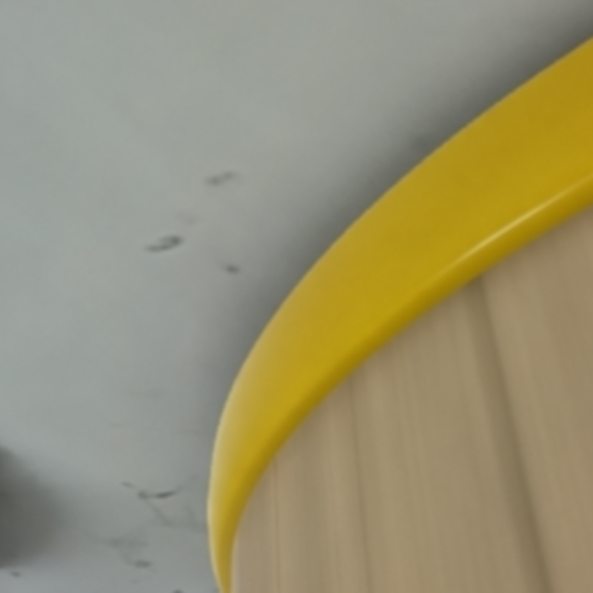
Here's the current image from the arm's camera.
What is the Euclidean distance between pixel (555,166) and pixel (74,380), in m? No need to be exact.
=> 0.09 m.
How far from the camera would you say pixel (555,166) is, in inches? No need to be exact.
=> 3 in.
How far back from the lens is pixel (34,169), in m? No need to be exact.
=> 0.10 m.
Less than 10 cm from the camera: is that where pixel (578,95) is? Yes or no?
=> Yes.
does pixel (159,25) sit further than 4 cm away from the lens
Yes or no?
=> Yes.
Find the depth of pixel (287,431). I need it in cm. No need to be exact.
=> 10 cm.
